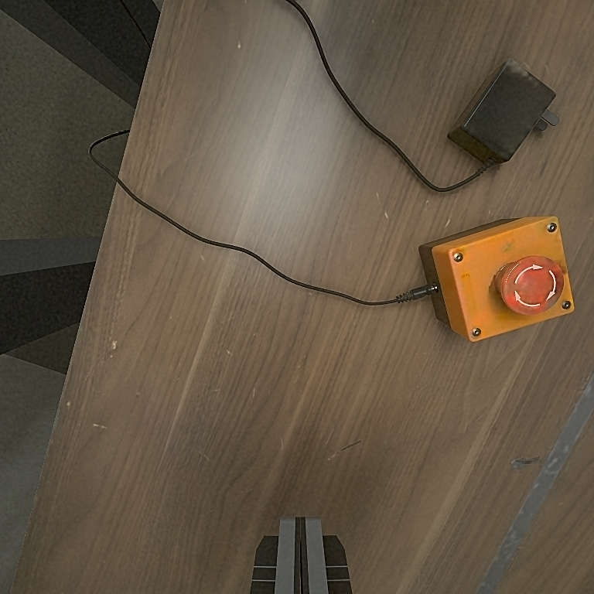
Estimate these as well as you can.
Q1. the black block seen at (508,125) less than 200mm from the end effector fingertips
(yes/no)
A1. No

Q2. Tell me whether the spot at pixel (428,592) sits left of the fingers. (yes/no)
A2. No

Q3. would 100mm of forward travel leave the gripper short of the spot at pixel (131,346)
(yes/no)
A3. Yes

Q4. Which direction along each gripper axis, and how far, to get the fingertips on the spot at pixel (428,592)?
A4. 140mm to the right, 276mm down, 210mm forward

